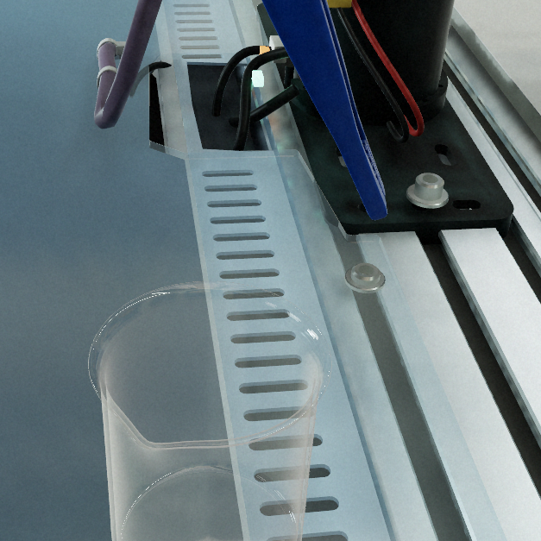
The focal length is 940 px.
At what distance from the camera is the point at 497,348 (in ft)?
0.938

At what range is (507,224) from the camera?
1.115ft

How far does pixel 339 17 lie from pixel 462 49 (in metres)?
0.158

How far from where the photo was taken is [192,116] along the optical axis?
0.393 metres

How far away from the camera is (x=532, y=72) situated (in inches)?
17.48

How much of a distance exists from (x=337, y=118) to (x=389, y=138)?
22.9 centimetres

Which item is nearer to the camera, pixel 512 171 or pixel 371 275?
pixel 371 275

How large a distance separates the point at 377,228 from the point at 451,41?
8.48 inches

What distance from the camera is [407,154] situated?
0.367 metres

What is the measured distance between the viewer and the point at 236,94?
430 millimetres

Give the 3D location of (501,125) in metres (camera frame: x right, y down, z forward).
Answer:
(0.106, -0.066, 0.431)

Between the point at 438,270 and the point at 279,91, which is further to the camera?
the point at 279,91

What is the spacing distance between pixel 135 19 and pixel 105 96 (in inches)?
3.46

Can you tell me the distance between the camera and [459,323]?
30.3 cm

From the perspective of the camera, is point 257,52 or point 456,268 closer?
point 456,268

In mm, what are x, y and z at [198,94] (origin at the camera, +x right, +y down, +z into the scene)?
(-33, -80, 428)

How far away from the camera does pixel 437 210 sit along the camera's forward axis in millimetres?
337
